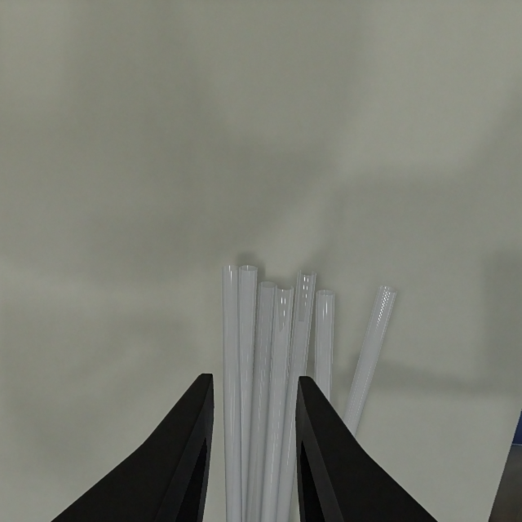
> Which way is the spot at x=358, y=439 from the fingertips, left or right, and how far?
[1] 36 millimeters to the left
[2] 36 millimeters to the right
2
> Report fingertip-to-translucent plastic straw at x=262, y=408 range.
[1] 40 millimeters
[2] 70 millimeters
1
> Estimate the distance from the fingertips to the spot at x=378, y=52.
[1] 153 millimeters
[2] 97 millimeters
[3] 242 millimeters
2
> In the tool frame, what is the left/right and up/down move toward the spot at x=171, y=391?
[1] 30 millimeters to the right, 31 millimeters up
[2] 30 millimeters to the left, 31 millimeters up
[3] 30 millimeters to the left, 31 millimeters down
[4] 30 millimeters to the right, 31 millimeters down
3
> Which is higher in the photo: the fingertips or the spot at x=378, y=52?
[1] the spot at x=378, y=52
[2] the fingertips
1
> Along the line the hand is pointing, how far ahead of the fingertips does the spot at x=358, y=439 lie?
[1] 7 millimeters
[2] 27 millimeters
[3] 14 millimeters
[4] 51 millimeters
2
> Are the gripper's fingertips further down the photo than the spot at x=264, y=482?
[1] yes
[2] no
2
